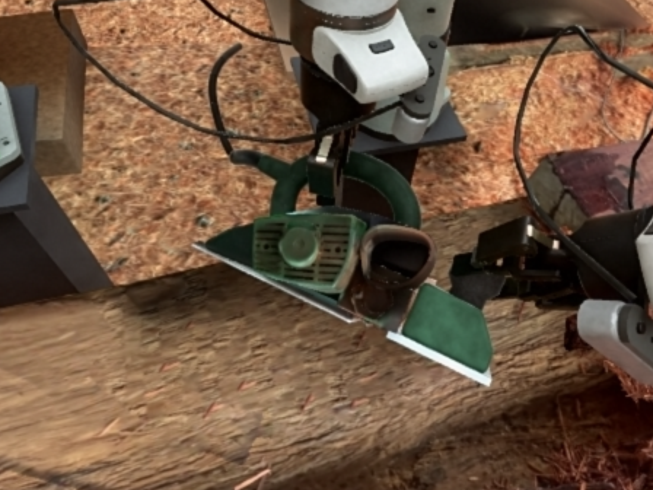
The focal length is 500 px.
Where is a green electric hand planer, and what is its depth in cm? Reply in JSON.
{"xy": [376, 292], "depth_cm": 46.3}
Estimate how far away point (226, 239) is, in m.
0.512
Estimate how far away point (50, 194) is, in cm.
85.4
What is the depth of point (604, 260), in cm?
37.7
